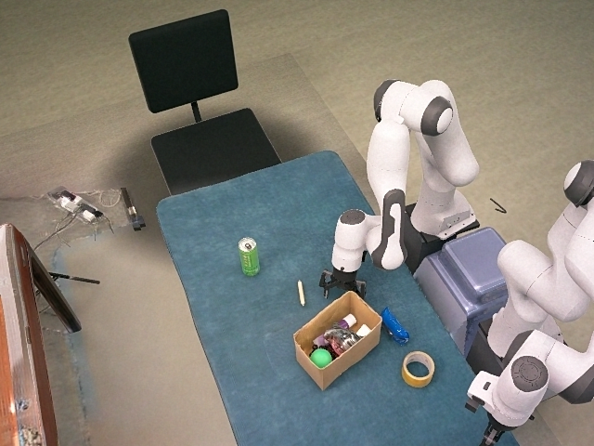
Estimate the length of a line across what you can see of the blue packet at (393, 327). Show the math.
True size ≈ 11.6 cm
Opposite edges: (381, 312), (405, 342)
Apparent size = √((405 − 381)² + (342 − 312)²) = 38 px
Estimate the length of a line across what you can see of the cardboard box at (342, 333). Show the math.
True size ≈ 26.6 cm
Opposite edges: (302, 367), (372, 309)
Apparent size = √((372 − 302)² + (367 − 309)²) = 91 px
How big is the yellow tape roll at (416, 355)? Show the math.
True size ≈ 10.2 cm
Opposite edges: (418, 351), (418, 387)
Apparent size = 387 − 351 = 36 px
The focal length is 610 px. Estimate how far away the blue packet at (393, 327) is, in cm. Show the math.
Depth = focal length × true size ÷ apparent size = 610 × 11.6 ÷ 38 = 186.2 cm
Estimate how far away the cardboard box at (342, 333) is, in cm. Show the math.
Depth = focal length × true size ÷ apparent size = 610 × 26.6 ÷ 91 = 178.3 cm
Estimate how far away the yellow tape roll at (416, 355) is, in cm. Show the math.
Depth = focal length × true size ÷ apparent size = 610 × 10.2 ÷ 36 = 172.8 cm
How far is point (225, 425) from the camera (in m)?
2.498
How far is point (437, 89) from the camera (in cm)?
163.5
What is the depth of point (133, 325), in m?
2.793
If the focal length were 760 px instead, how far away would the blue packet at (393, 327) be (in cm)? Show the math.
Depth = focal length × true size ÷ apparent size = 760 × 11.6 ÷ 38 = 232.0 cm
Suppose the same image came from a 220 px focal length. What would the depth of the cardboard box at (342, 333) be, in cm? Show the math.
Depth = focal length × true size ÷ apparent size = 220 × 26.6 ÷ 91 = 64.3 cm
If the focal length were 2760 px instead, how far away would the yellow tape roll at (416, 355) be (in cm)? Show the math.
Depth = focal length × true size ÷ apparent size = 2760 × 10.2 ÷ 36 = 782.0 cm
